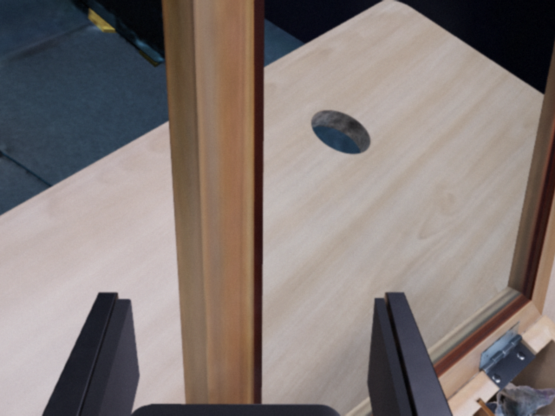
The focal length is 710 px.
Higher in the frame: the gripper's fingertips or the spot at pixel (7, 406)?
the gripper's fingertips

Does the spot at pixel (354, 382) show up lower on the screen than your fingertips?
yes

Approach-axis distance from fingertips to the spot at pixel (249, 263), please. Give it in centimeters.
3.2 centimeters

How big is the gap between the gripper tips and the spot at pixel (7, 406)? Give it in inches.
8.5 inches

